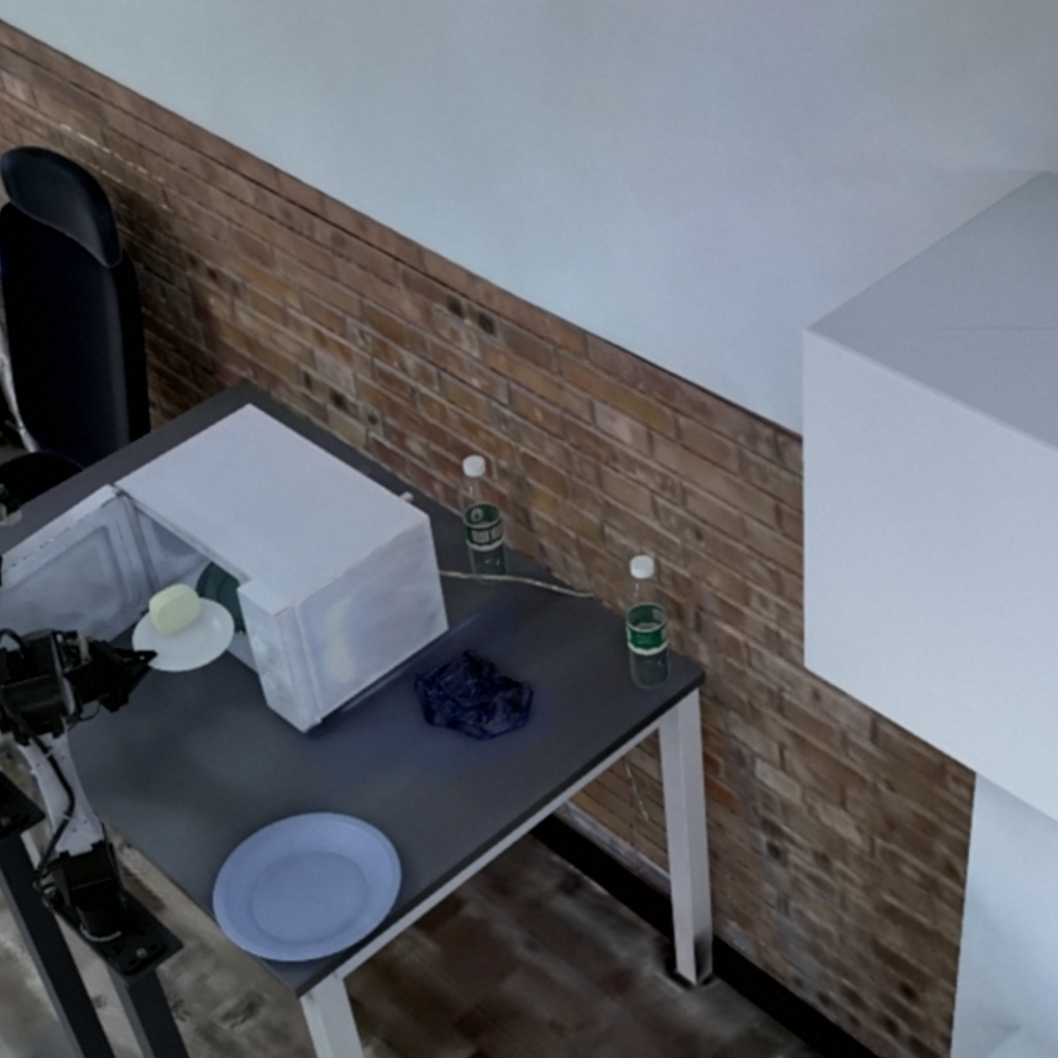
<question>For a two-finger grasp, how wide is the dark blue crumpled cloth? Give it in m. Answer in a sentence.</question>
<answer>The real-world width of the dark blue crumpled cloth is close to 0.16 m.</answer>
<question>I'm wondering whether the pale blue plate at [311, 885] is less wide than 0.16 m. (Y/N)</question>
<answer>N</answer>
